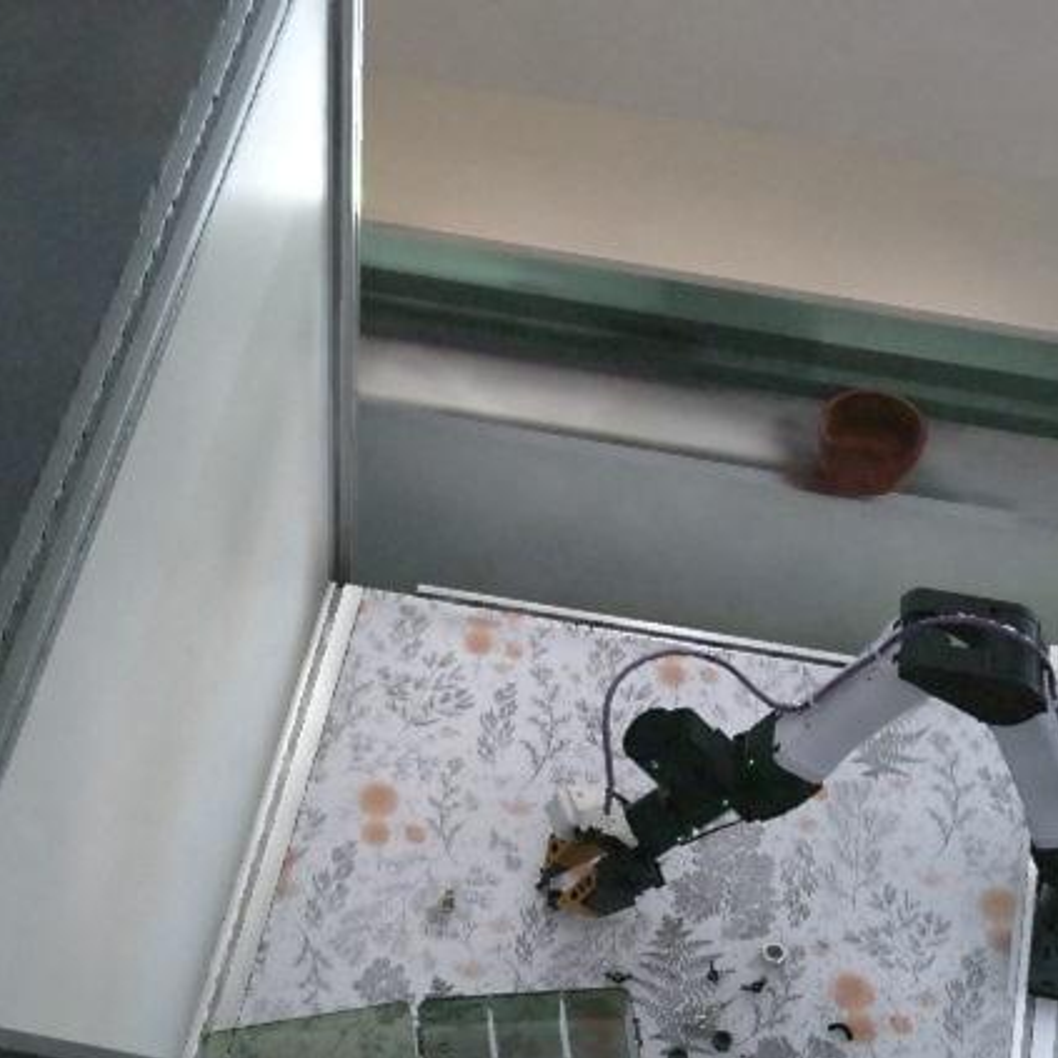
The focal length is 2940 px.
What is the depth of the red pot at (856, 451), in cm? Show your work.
Actual span ≈ 11.4 cm
Opposite edges: (817, 441), (925, 441)
Span in pixels = 925 - 817 = 108 px
Depth = focal length · actual span / span in pixels = 2940 · 11.4 / 108 = 310.3 cm
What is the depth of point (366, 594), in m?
3.04
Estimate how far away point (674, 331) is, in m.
3.11
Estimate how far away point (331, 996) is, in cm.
273.8
